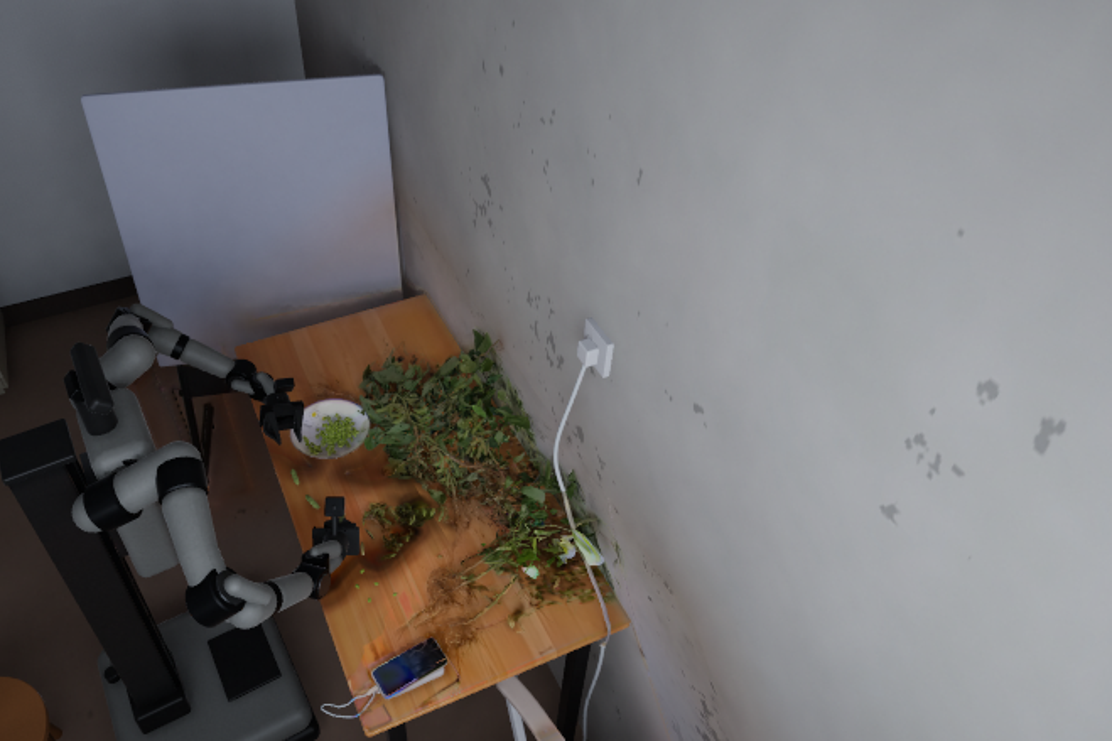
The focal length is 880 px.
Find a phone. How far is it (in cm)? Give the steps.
Location: (405, 669)
Endpoints: (377, 686), (440, 649)
Size in the image = sqrt((440 - 377)**2 + (686 - 649)**2) = 73 px
Real size ~ 14.6 cm
Distance = focal length * real size / size in the image = 880 * 14.6 / 73 = 176.0 cm
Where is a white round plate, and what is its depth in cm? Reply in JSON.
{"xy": [343, 407], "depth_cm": 233.5}
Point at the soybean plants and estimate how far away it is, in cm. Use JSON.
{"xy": [496, 559], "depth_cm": 193.2}
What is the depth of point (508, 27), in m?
1.655
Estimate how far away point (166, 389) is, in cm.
343.8
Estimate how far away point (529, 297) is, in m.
1.944
